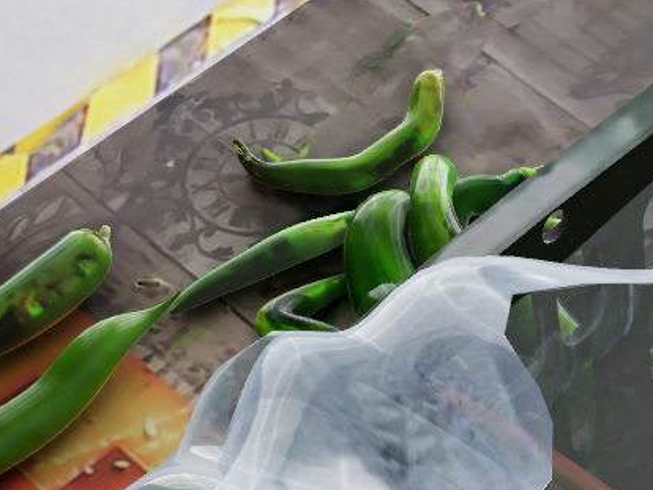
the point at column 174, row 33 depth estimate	217.2 centimeters
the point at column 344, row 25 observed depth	112.7 centimeters
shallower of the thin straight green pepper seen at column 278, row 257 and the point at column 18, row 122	The thin straight green pepper seen at column 278, row 257
